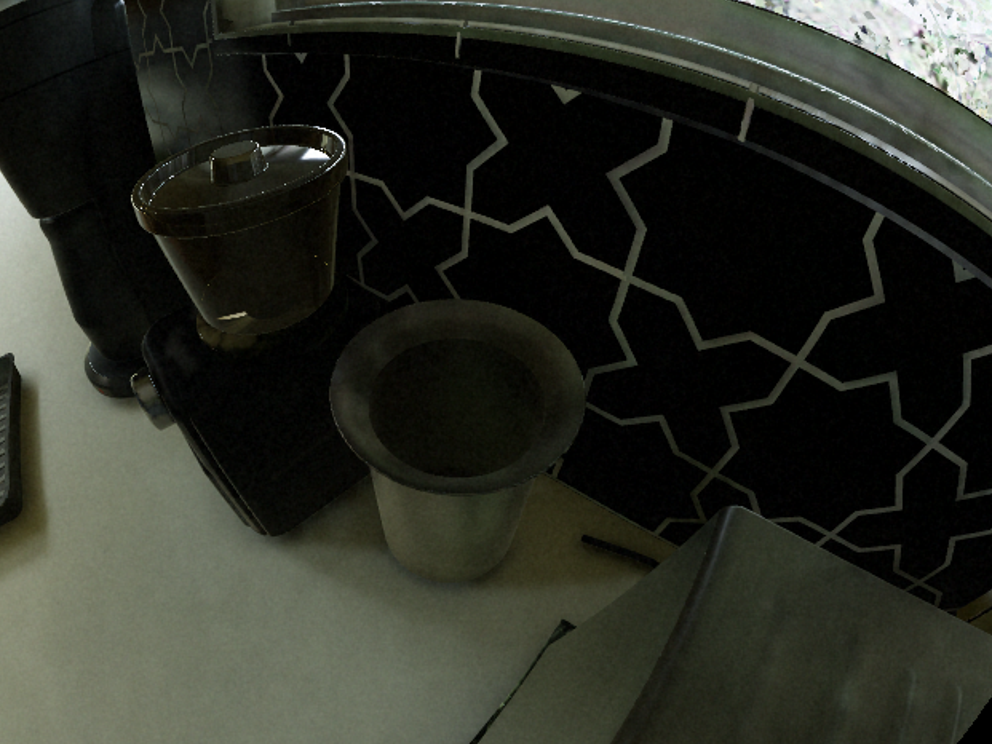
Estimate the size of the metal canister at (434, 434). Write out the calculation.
True size ≈ 15.6 cm
Opposite edges: (381, 521), (511, 309)
Size in the image = √((511 − 381)² + (521 − 309)²) = 249 px
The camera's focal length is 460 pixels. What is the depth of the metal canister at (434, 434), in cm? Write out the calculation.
Depth = focal length × true size / size in the image = 460 × 15.6 / 249 = 28.8 cm
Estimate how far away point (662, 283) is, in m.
0.223
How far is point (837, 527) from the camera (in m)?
0.205
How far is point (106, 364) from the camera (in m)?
0.433
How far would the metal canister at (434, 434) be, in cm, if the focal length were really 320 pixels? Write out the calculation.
Depth = focal length × true size / size in the image = 320 × 15.6 / 249 = 20.0 cm
